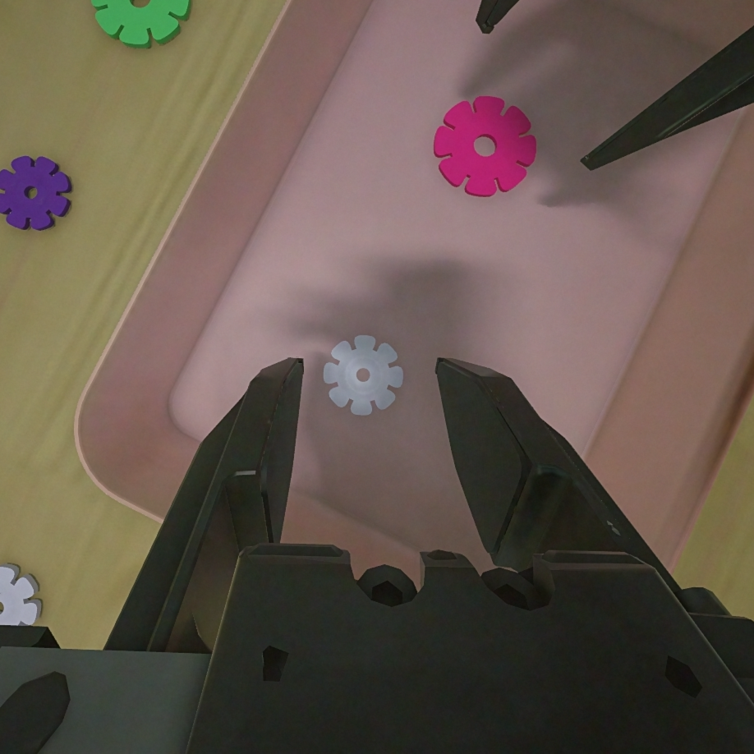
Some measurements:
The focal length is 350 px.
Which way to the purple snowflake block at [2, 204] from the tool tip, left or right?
Left
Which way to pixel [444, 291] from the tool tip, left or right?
Right
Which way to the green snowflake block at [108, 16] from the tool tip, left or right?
Left
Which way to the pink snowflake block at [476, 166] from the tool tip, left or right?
Right
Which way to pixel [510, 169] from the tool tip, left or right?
Right
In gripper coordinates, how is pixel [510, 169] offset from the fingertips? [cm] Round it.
6 cm right, then 5 cm up, then 7 cm forward
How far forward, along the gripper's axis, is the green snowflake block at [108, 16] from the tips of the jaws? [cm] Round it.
~10 cm
